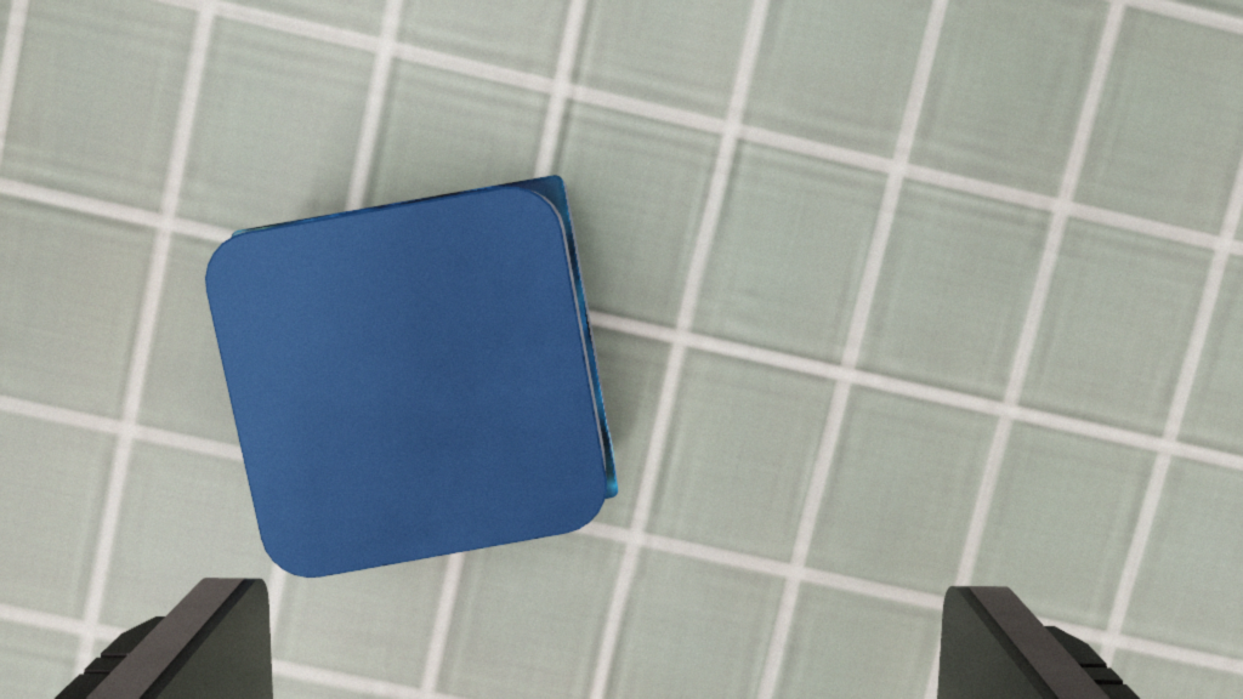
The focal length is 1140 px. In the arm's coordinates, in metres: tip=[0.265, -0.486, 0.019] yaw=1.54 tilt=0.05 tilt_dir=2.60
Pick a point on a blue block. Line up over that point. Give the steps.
Blue block: at (415, 320)
Where the gripper would land: (599, 498)
Gap right in the picture ≈ -0.032 m
Gap up in the picture ≈ 0.036 m
Picture right, in the arm's axes = (cos(yaw), sin(yaw)) = (cos(1.54), sin(1.54)) = (0.031, 1.000)
Picture up, in the arm's axes = (-sin(yaw), cos(yaw)) = (-1.000, 0.031)
Move = gap right × picture right + gap up × picture up = -0.032 × (0.031, 1.000) + 0.036 × (-1.000, 0.031) = (-0.037, -0.031) m
Goal = tip + move = (0.265, -0.486) + (-0.037, -0.031) = (0.228, -0.517) m
Length of the move = √((-0.037)² + (-0.031)²) = 0.048 m
Lined up already (within 0.02 m)? 0.048 ≥ 0.02, so no
